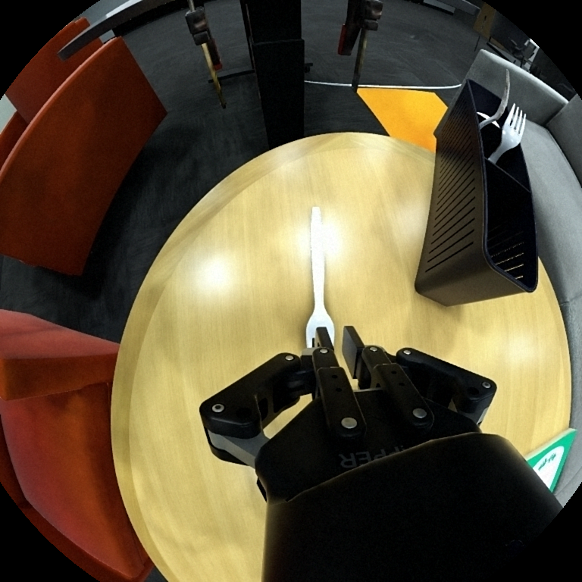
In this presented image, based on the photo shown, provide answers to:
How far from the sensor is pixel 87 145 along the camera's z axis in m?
0.461

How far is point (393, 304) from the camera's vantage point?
0.217 metres

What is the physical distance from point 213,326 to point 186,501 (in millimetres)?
218

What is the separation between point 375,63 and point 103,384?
7.003 ft

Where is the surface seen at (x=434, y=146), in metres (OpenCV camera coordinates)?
(0.709, -0.713, 0.885)

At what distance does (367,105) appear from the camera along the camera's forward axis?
939 millimetres

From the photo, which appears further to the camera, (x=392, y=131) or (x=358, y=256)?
(x=392, y=131)

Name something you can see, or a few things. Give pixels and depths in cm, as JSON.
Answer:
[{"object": "black cutlery holder", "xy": [469, 194], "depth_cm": 13.9}, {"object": "white fork", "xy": [316, 250], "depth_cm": 22.4}]

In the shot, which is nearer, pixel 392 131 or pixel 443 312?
pixel 443 312

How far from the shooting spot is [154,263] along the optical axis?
0.230 meters

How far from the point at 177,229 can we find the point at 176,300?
77mm

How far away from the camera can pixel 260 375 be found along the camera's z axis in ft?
0.331

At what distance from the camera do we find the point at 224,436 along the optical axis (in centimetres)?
7.3

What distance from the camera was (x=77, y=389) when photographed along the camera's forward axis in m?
0.312

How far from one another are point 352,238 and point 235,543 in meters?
0.389

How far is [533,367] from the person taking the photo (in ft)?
0.641

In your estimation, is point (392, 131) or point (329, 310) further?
point (392, 131)

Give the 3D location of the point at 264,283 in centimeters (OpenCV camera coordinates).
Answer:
(-2.4, -0.7, 22.3)
